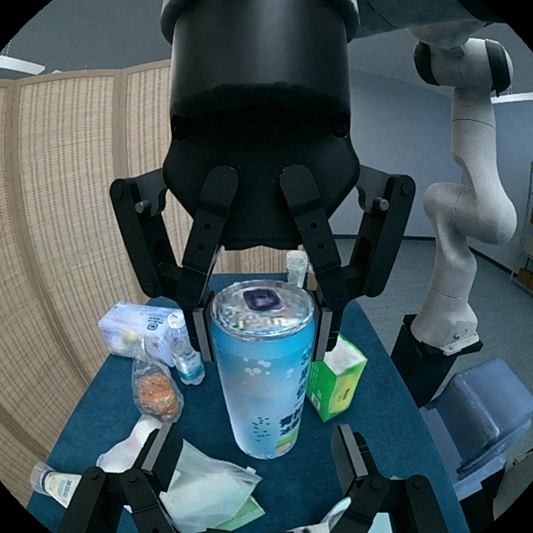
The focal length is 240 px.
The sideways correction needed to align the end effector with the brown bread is nineteen centimetres to the left.
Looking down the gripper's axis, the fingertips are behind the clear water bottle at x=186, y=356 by twenty-seven centimetres.
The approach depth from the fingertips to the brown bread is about twenty centimetres.
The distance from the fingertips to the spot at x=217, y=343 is six centimetres.
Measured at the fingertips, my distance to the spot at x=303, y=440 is twenty-nine centimetres.
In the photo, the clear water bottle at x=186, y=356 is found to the left of the gripper.
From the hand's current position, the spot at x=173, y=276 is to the left.
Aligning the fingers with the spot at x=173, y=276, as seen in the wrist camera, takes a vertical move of nine centimetres up.
